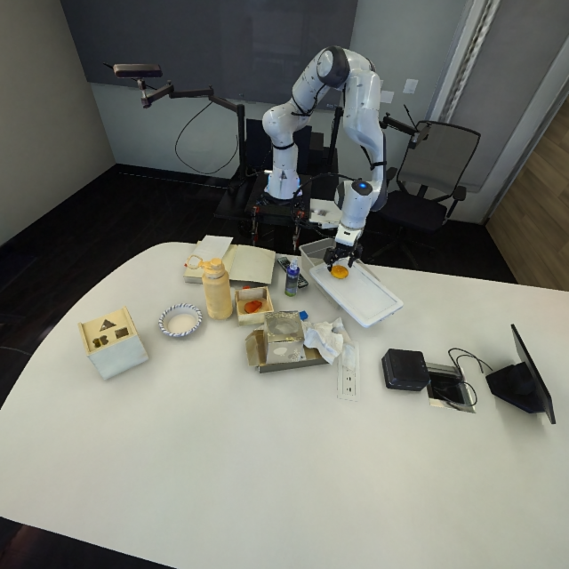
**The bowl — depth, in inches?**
43.8in.

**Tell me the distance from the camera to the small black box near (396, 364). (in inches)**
38.4in.

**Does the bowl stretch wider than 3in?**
Yes.

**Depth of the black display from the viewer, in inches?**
38.6in.

